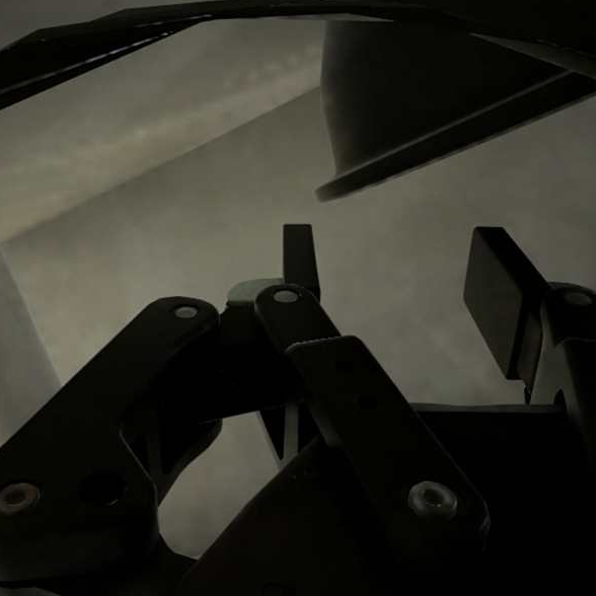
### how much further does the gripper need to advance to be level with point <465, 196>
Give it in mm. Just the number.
157

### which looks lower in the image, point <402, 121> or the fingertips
the fingertips

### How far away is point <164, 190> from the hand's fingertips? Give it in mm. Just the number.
236

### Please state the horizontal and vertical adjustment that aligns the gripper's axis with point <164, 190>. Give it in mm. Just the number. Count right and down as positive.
(-92, 55)

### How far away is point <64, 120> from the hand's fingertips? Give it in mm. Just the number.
108

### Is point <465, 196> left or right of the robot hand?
right

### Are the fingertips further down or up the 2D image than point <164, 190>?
down

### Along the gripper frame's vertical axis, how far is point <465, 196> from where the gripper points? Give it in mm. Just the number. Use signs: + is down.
39

